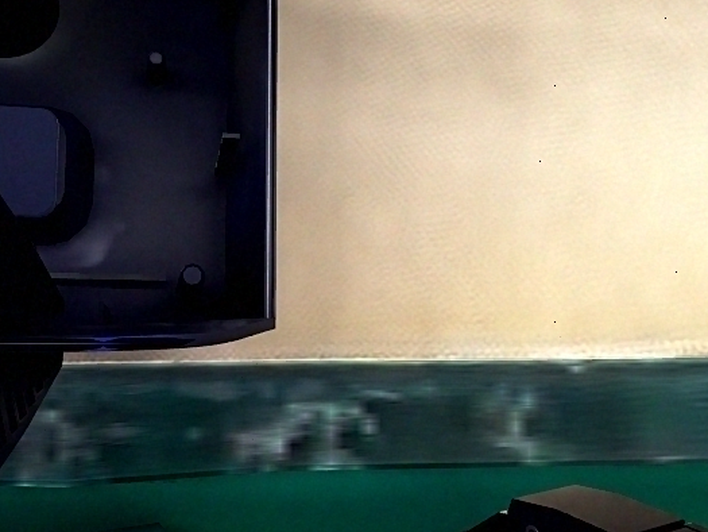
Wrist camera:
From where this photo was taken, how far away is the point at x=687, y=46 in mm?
496 millimetres

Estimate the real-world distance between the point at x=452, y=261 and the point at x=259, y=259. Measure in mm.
254 millimetres

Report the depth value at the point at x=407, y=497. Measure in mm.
442 millimetres

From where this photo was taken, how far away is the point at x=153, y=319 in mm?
240 millimetres

